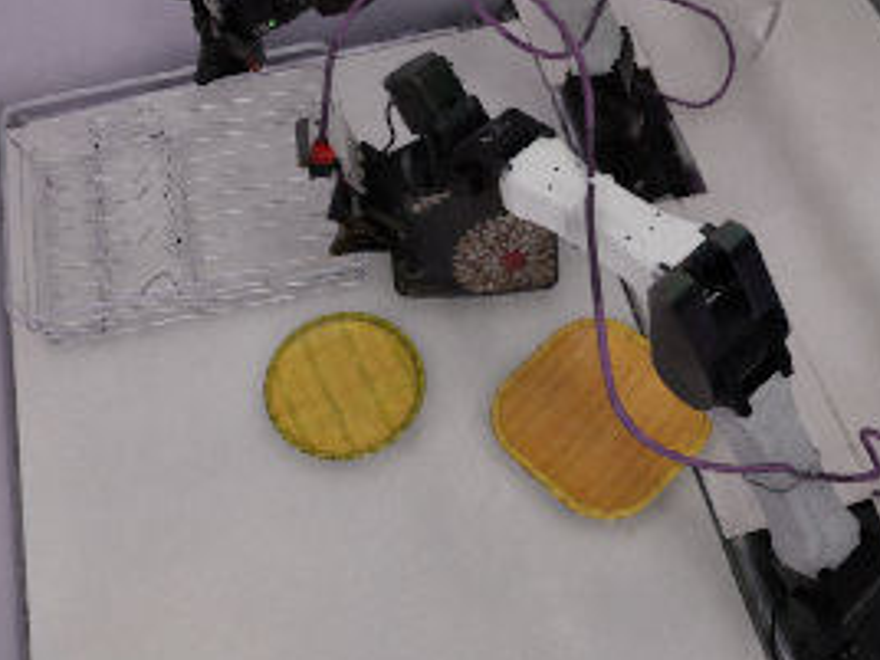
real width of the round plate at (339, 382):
0.18 m
